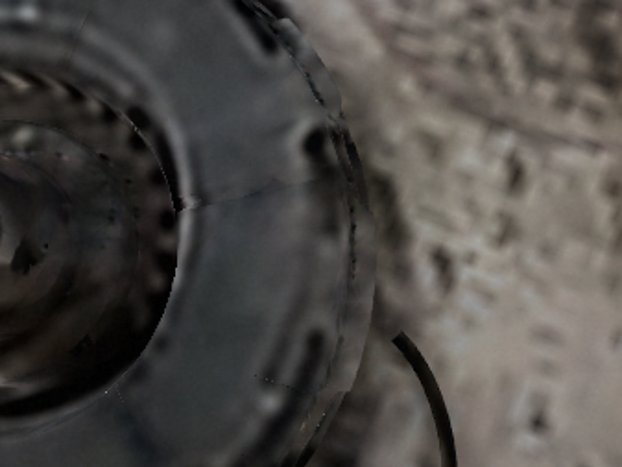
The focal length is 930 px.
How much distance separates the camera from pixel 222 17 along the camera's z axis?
0.441ft

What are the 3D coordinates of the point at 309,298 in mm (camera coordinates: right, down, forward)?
(0, 9, 128)

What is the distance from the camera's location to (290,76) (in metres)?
0.132

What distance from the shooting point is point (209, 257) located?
130 mm

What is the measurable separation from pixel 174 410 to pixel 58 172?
37 millimetres

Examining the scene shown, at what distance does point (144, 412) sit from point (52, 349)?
15 millimetres

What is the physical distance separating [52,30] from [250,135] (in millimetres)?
33

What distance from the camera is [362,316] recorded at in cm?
13.2

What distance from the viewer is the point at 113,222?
0.433 feet

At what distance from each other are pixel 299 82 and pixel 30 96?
0.134ft

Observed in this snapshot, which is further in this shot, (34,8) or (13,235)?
(34,8)

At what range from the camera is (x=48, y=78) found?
0.452 ft

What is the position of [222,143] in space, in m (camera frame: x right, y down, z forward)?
(-0.012, -0.013, 0.132)

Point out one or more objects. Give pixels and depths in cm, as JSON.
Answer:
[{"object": "thin black curved strip", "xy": [445, 445], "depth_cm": 13.4}]

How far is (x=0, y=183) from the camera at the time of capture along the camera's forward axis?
0.384ft

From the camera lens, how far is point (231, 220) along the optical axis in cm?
13.0

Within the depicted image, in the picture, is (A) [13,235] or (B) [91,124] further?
(B) [91,124]
